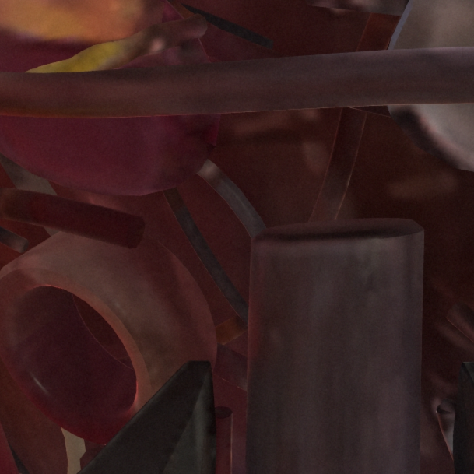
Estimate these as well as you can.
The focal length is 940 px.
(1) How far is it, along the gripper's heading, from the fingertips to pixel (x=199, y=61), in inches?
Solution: 0.5 inches.
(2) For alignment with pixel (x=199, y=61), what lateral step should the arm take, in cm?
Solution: 1.6 centimeters to the left.
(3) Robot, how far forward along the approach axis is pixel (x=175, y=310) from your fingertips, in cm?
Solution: 1.9 centimeters.
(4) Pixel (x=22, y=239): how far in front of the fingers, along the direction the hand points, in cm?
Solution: 2.6 centimeters.
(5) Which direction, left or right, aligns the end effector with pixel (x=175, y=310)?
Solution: Left.
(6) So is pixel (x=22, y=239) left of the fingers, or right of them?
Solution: Left.
